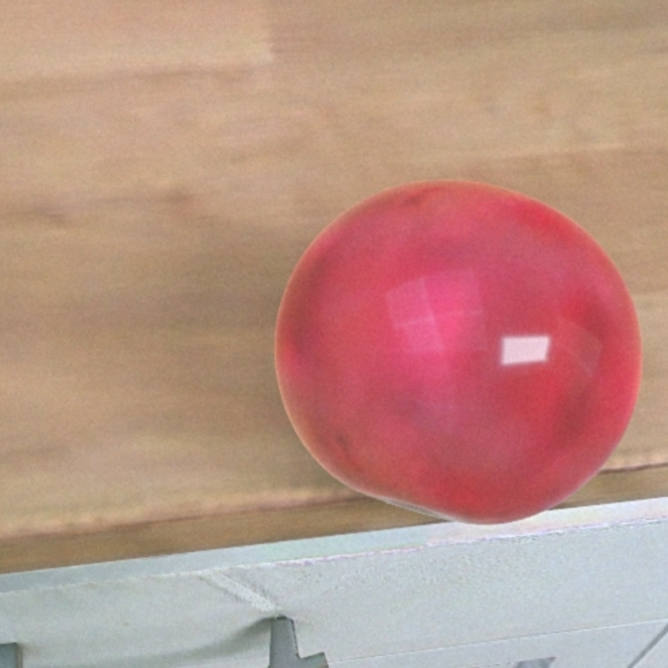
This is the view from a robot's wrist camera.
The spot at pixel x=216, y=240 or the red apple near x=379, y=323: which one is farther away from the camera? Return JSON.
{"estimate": "spot at pixel x=216, y=240"}
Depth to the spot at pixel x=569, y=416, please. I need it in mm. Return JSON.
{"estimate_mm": 190}
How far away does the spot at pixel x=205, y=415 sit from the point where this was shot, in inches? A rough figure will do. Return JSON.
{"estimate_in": 10}
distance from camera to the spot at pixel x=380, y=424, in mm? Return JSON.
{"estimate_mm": 191}
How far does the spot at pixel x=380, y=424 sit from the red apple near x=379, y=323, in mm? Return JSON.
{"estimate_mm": 19}
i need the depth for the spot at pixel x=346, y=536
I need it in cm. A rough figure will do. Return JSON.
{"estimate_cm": 35}
